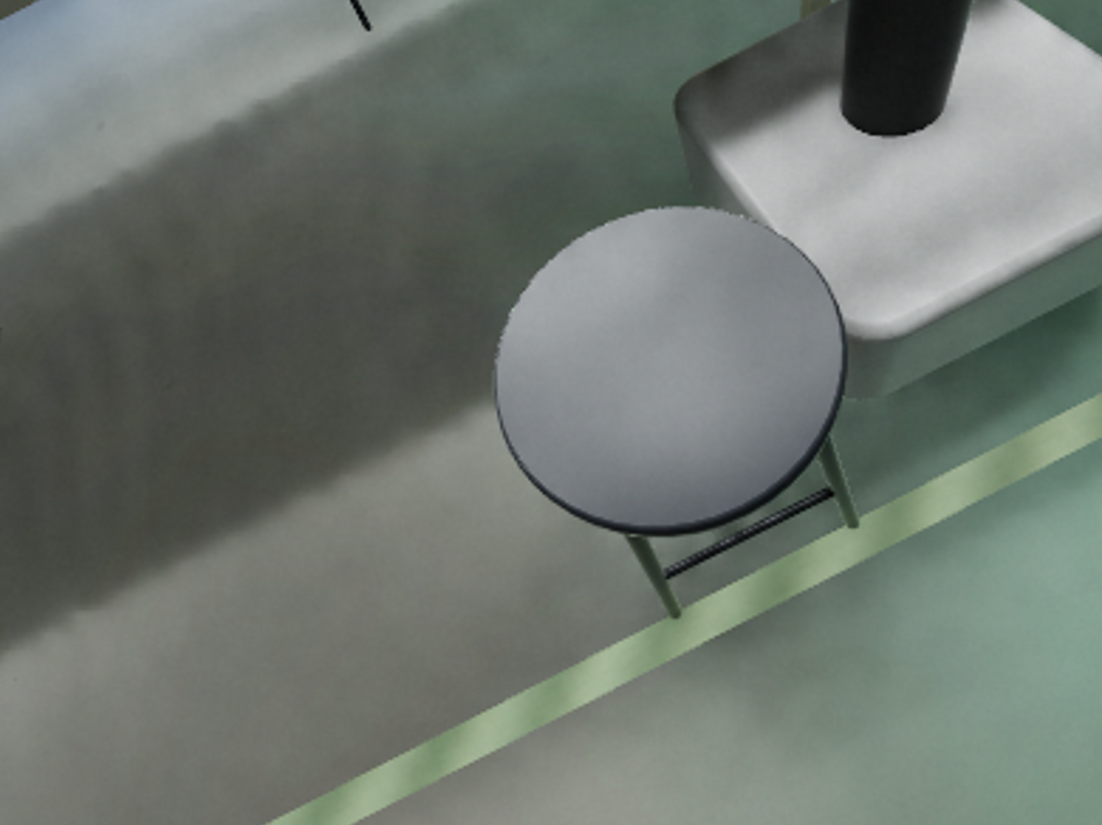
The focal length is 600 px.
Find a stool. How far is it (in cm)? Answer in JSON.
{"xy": [733, 337], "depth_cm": 49.2}
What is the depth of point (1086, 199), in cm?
66.7
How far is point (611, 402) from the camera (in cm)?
49.2
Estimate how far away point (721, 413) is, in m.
0.465
